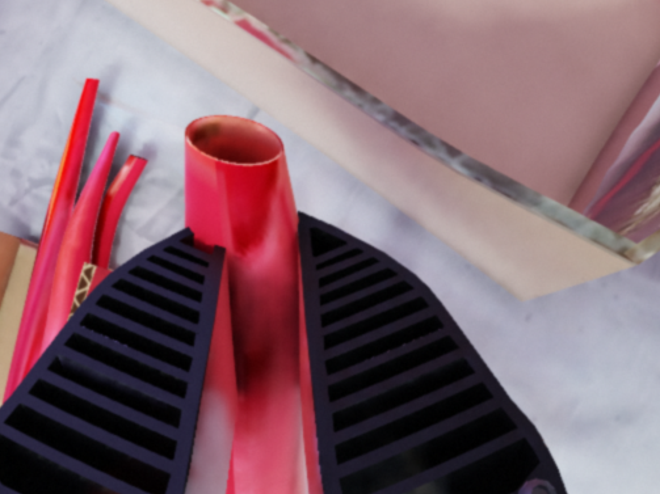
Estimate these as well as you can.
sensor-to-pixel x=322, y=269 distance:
8.1 centimeters
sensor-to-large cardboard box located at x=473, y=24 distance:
27.0 centimeters
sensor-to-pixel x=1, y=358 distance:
28.2 centimeters
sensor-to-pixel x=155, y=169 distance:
28.8 centimeters
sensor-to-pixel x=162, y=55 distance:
29.8 centimeters
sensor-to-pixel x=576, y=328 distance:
24.4 centimeters
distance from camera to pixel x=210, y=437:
7.4 centimeters
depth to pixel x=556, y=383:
24.2 centimeters
